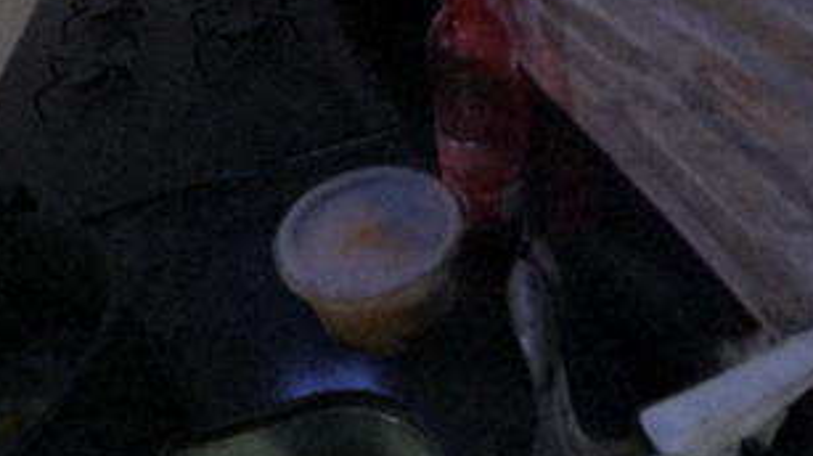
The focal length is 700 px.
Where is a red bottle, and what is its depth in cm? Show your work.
Pixel: (459, 94)
Edge pixels: (437, 140), (519, 130)
Size in pixels = √((519 - 437)² + (140 - 130)²) = 83 px
Real size ≈ 5.4 cm
Distance = focal length × real size / size in pixels = 700 × 5.4 / 83 = 45.5 cm
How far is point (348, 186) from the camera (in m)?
0.480
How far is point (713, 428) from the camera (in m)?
0.199
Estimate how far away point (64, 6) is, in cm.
116.8
